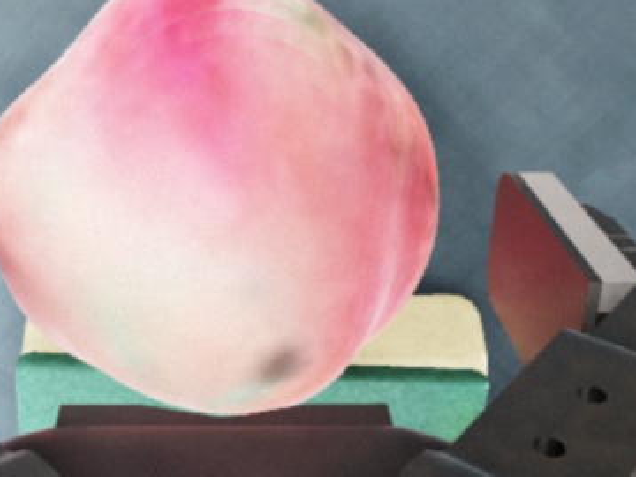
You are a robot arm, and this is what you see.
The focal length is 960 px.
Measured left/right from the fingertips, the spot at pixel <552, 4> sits 0.067 m to the right.
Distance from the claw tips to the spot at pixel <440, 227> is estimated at 0.073 m.
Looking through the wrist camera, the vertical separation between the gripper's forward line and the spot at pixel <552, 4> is 0.023 m up.
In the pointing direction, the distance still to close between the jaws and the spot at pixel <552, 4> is 0.049 m.
